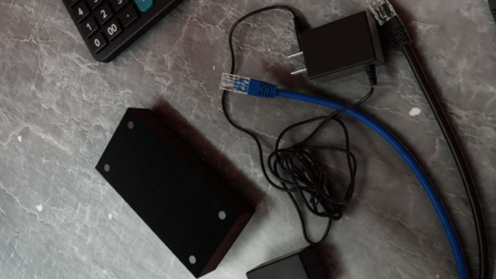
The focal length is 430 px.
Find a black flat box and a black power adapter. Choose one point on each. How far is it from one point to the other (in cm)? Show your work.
Black flat box: pixel (176, 173), depth ≈ 35.1 cm
Black power adapter: pixel (355, 46), depth ≈ 28.9 cm
Difference in the image plane ≈ 16.5 cm
Depth difference = 35.1 - 28.9 = 6.2 cm
Total distance = sqrt(difference in the image plane^2 + depth difference^2) = sqrt(16.5^2 + 6.2^2) = 17.6 cm
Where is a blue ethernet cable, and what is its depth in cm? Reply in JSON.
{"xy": [453, 242], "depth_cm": 28.2}
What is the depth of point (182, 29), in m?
0.38
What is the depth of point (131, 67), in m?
0.41
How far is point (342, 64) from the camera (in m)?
0.29
